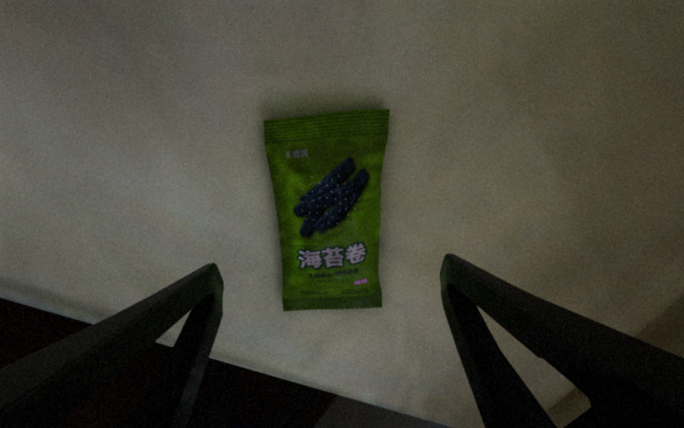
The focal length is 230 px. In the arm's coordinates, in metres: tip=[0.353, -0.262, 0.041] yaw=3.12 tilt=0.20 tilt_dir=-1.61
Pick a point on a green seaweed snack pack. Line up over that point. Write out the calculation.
Green seaweed snack pack: pixel (316, 164)
Where the gripper would land: (330, 224)
Offset right in the image: about -0.008 m
Offset up in the image: about 0.038 m
Image right, in the arm's axes = (cos(yaw), sin(yaw)) = (cos(3.12), sin(3.12)) = (-1.000, 0.022)
Image up, in the arm's axes = (-sin(yaw), cos(yaw)) = (-0.022, -1.000)
Move = offset right * image right + offset up * image up = -0.008 * (-1.000, 0.022) + 0.038 * (-0.022, -1.000) = (0.007, -0.038) m
Target = tip + move = (0.353, -0.262) + (0.007, -0.038) = (0.360, -0.300) m
Length of the move = sqrt(0.007^2 + (-0.038)^2) = 0.039 m
Lined up to begin with (within 0.02 m)? 0.039 >= 0.02, so no
